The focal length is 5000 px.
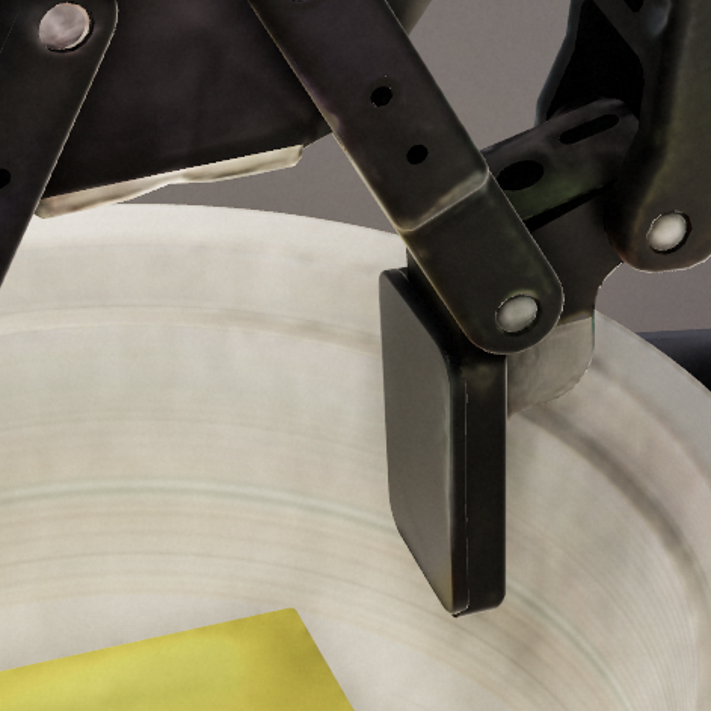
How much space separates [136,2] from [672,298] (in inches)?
56.56

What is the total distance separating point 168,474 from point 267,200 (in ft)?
4.194

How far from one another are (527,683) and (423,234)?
89mm

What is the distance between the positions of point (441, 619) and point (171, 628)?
36mm

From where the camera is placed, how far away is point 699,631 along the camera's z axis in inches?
22.38

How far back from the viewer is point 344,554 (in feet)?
2.053

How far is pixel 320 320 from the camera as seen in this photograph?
0.618 metres

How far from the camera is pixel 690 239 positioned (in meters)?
0.555

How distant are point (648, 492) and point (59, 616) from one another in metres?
0.085

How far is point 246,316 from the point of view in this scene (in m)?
0.620

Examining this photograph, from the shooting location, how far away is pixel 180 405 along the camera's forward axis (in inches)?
24.56

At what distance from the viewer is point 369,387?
0.616m

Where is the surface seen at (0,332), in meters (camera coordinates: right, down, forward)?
(-0.044, -0.003, 0.618)

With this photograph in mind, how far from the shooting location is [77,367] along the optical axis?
0.622 meters

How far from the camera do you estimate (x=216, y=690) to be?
0.592 m

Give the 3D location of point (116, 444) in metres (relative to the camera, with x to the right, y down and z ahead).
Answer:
(-0.030, 0.011, 0.626)

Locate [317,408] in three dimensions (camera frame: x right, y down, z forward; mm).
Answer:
(-5, 7, 620)
